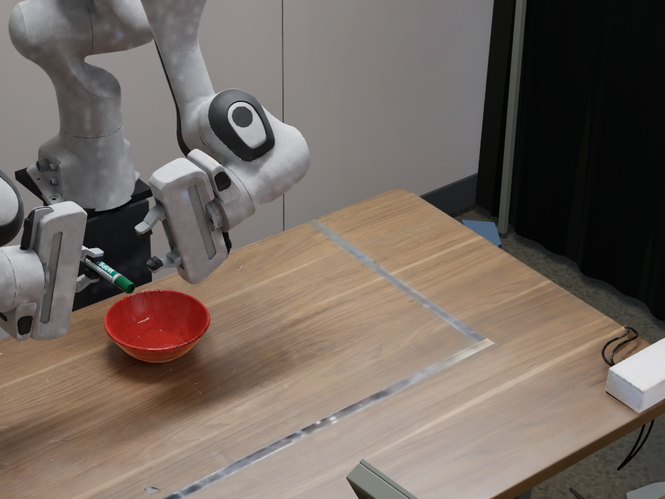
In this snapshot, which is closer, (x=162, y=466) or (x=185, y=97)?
(x=162, y=466)

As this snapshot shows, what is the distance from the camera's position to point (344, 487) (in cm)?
210.1

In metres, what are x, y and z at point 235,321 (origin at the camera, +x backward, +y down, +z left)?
(-2.433, 0.116, 0.157)

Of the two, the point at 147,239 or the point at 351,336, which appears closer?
the point at 351,336

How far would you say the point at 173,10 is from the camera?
2.208m

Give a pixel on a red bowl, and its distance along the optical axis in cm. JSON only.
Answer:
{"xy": [161, 337], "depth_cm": 238.3}

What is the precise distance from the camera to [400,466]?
214.2 cm

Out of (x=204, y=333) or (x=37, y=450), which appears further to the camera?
(x=204, y=333)

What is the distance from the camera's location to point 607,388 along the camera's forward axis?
7.525 ft

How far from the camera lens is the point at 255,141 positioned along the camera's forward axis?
2200 mm

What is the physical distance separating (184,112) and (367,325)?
1.494ft

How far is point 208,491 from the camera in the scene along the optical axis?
208.6 centimetres

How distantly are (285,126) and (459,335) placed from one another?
1.491 ft

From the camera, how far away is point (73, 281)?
6.980 feet

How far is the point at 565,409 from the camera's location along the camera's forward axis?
226.5 cm

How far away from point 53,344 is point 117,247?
41.8cm

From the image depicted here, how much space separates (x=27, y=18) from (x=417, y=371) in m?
0.871

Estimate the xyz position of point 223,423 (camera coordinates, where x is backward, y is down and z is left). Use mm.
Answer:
(-2211, 256, 161)
